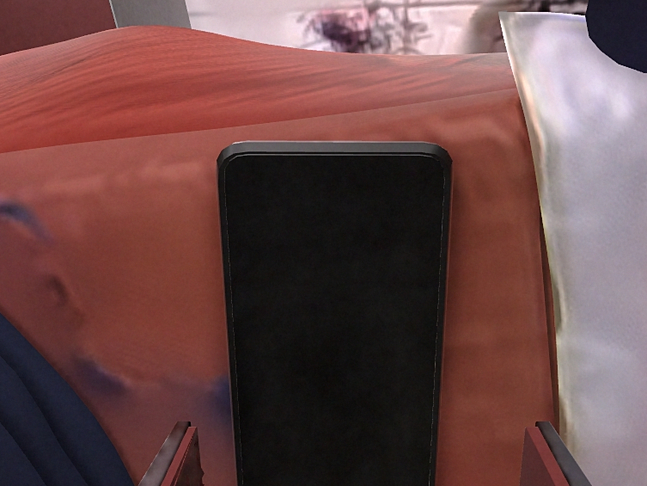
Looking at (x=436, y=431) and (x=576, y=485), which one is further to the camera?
(x=436, y=431)

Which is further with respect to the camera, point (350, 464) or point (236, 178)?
point (350, 464)

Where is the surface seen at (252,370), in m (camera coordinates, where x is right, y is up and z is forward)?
(-0.022, -0.039, 0.173)

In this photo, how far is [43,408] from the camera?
181 millimetres

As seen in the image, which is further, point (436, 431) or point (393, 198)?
point (436, 431)

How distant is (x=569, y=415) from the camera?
17.0cm

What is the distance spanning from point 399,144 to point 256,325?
0.225 ft

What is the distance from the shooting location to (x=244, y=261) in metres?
0.163

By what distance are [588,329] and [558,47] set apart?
0.274 ft

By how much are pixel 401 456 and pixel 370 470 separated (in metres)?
0.012

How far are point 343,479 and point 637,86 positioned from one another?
151mm

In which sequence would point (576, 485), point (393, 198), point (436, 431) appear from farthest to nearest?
point (436, 431) > point (393, 198) > point (576, 485)

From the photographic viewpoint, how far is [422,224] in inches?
6.18

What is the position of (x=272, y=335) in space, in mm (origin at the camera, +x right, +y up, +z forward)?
(-15, -28, 169)

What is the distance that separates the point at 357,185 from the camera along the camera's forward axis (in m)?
0.155

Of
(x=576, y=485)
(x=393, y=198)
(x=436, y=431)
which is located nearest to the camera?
(x=576, y=485)

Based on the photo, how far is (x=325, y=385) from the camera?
0.568 ft

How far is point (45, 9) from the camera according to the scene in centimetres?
48.7

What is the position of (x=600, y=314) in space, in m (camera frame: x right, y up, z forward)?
(0.083, -0.021, 0.161)

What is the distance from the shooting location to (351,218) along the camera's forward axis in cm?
15.7

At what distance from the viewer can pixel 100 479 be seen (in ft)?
0.619

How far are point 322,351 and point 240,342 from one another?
0.025m

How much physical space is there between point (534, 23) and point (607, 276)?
7.8cm
